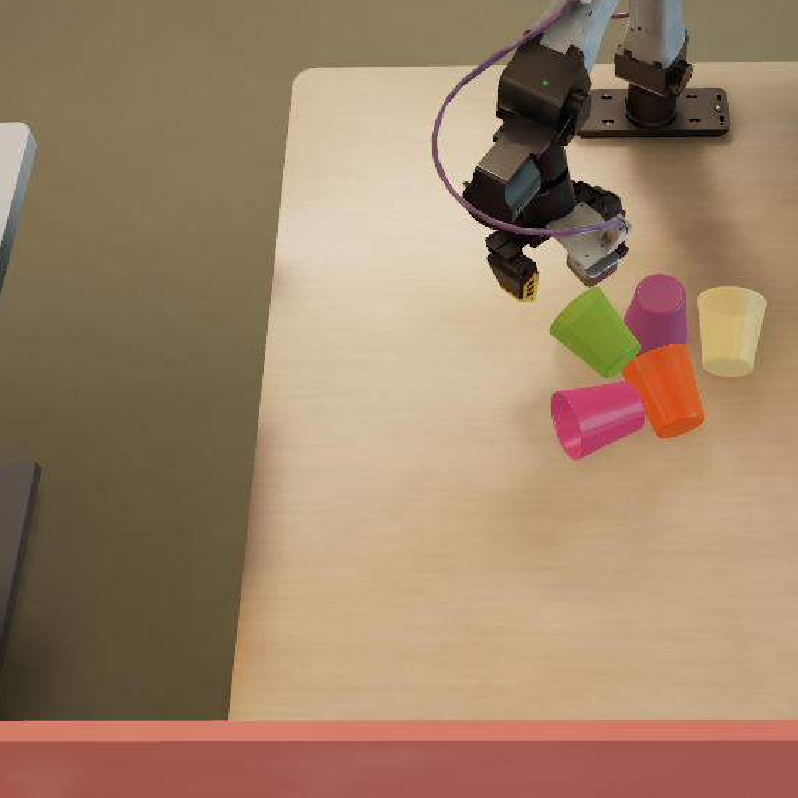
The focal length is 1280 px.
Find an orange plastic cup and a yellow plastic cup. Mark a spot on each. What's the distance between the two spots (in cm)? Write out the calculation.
Orange plastic cup: pixel (675, 399), depth ≈ 138.4 cm
Yellow plastic cup: pixel (722, 308), depth ≈ 143.4 cm
Difference across the image ≈ 11.6 cm
Depth difference = 143.4 - 138.4 = 5.0 cm
Total distance = sqrt(difference across the image^2 + depth difference^2) = sqrt(11.6^2 + 5.0^2) = 12.6 cm
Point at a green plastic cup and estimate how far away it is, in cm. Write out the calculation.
Pixel: (591, 339)
Edge pixels: (576, 354), (619, 314)
Span in pixels = sqrt((619 - 576)^2 + (354 - 314)^2) = 59 px
Real span ≈ 6.6 cm
Depth = focal length * real span / span in pixels = 1280 * 6.6 / 59 = 143.2 cm
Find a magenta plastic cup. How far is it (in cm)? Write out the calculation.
Pixel: (594, 414)
Edge pixels: (555, 431), (637, 391)
Span in pixels = sqrt((637 - 555)^2 + (431 - 391)^2) = 91 px
Real span ≈ 10.5 cm
Depth = focal length * real span / span in pixels = 1280 * 10.5 / 91 = 147.7 cm
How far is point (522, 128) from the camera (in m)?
1.258
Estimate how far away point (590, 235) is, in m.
1.312
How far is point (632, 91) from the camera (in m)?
1.598
